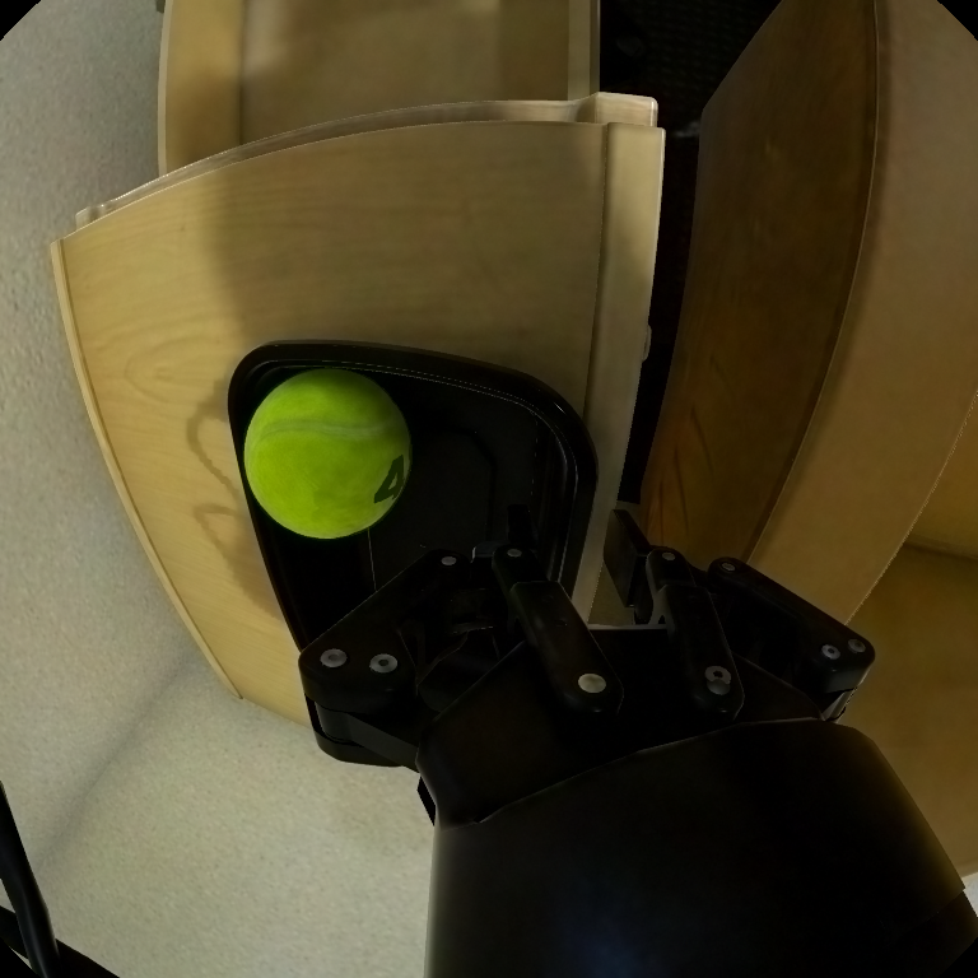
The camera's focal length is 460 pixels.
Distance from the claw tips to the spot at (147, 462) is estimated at 0.306 m.
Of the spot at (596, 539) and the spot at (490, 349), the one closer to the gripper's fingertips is the spot at (596, 539).
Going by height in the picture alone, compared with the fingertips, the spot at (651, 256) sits higher.
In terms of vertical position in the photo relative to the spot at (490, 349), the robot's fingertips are further down.
